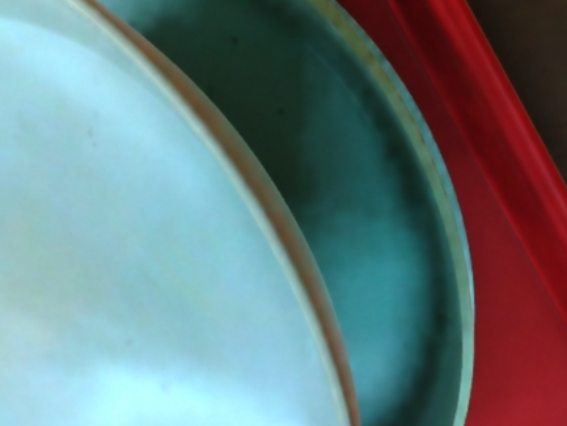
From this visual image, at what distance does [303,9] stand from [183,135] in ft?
0.129

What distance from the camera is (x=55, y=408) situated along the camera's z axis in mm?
138

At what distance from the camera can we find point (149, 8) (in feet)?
0.448

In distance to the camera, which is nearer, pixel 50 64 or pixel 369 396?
pixel 50 64

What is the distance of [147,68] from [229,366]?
0.203ft

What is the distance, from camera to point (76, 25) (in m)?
0.099

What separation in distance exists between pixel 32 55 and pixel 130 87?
0.077ft

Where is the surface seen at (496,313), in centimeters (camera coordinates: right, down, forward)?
(5.4, 2.6, 12.9)

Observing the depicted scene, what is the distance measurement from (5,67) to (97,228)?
3.6 cm

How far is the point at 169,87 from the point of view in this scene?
7.0 cm

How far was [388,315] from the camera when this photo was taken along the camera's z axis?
0.416ft

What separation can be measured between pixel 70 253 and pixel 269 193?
6.3 cm

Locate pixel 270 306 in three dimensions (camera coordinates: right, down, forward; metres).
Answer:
(-0.002, 0.017, 0.098)

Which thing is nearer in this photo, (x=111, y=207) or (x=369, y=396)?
(x=111, y=207)

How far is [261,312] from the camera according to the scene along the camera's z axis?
0.100 metres

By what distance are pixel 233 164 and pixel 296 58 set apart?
0.193 ft

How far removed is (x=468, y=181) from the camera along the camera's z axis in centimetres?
12.3

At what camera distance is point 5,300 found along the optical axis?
13.3 centimetres

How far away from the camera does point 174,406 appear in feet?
0.387

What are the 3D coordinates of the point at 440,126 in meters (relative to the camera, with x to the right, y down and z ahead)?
(0.038, -0.021, 0.122)

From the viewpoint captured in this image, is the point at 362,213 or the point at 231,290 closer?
the point at 231,290
